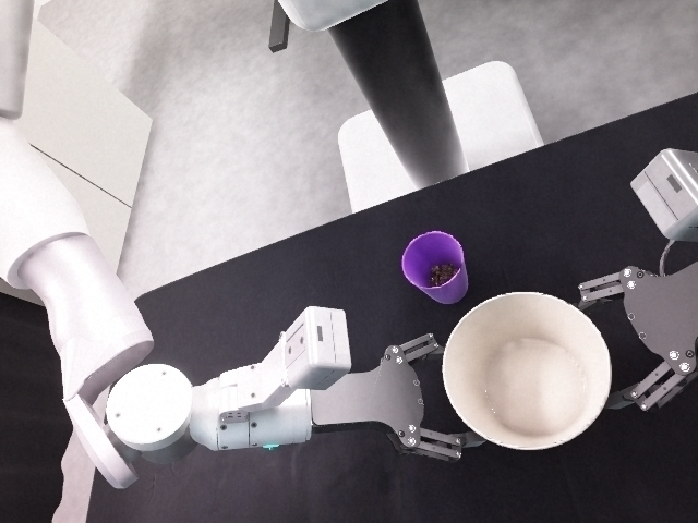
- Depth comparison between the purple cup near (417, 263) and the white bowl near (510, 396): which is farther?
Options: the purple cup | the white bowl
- the purple cup
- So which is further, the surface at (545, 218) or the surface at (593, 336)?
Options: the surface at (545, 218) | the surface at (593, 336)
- the surface at (545, 218)
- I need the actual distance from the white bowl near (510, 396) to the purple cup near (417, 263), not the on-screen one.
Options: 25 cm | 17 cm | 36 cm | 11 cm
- 17 cm
